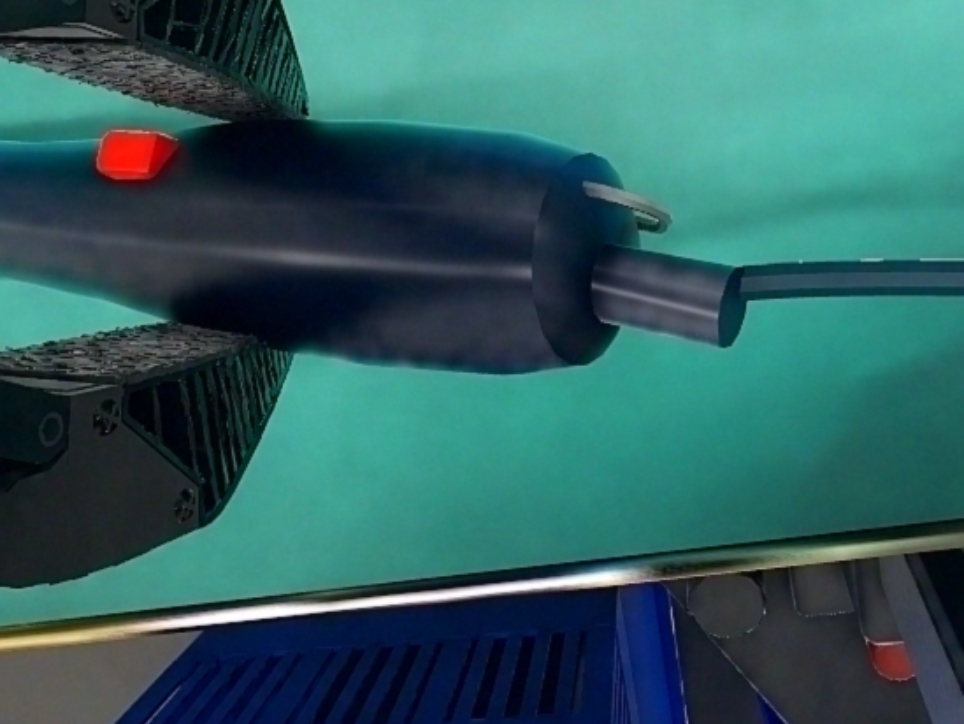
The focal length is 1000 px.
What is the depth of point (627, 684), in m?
0.820
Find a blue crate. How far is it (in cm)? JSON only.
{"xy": [262, 679], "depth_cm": 90.1}
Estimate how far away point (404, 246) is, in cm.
14.3
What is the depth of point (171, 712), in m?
0.753
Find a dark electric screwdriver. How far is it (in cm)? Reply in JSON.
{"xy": [538, 236], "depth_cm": 13.7}
